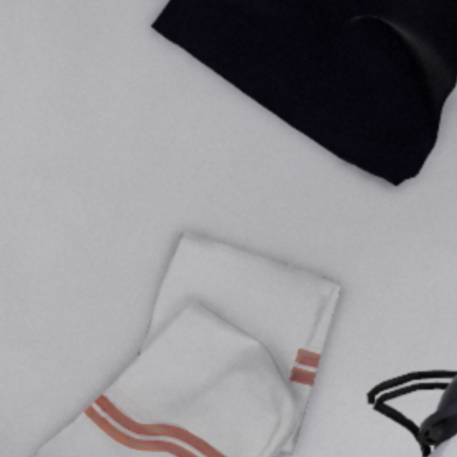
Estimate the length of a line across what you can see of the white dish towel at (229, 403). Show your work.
True size ≈ 15.7 cm
Endpoints: (141, 343), (295, 447)
Size in the image = √((295 - 141)² + (447 - 343)²) = 186 px
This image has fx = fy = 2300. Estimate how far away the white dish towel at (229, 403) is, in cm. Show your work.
Distance = focal length · true size / size in the image = 2300 · 15.7 / 186 = 194.1 cm
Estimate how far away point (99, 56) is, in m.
2.03
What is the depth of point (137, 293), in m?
1.95
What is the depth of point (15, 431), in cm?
191.3
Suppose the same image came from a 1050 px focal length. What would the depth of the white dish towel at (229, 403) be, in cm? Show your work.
Distance = focal length · true size / size in the image = 1050 · 15.7 / 186 = 88.6 cm
